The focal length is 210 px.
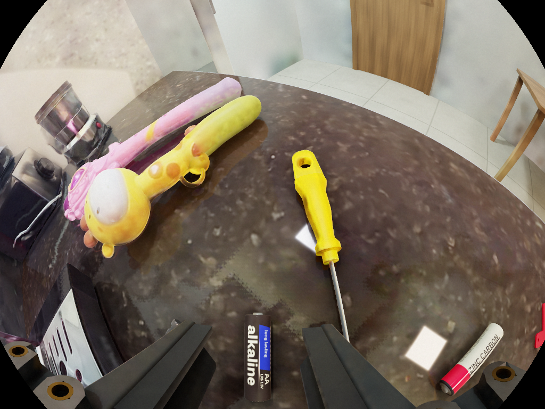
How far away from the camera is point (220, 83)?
0.684 feet

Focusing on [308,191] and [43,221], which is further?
[43,221]

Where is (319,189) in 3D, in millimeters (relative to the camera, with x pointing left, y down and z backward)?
(-30, -9, -129)

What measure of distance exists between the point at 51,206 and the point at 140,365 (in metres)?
0.409

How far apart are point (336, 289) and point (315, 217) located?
0.043m

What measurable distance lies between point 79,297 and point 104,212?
7.3cm

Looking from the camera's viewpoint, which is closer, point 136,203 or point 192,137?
point 136,203

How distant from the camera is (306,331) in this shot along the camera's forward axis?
6.8 cm

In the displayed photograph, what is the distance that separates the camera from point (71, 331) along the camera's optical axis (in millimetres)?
79

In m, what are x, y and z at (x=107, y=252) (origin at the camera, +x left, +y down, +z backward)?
(0.126, 0.037, -0.123)

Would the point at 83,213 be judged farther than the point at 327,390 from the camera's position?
Yes

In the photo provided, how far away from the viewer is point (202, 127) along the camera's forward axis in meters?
0.164

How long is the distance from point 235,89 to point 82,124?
0.315 metres

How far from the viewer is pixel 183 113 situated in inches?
8.06

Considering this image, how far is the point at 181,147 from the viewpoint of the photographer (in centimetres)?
15.6

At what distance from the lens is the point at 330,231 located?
0.115m

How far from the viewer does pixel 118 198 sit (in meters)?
0.123
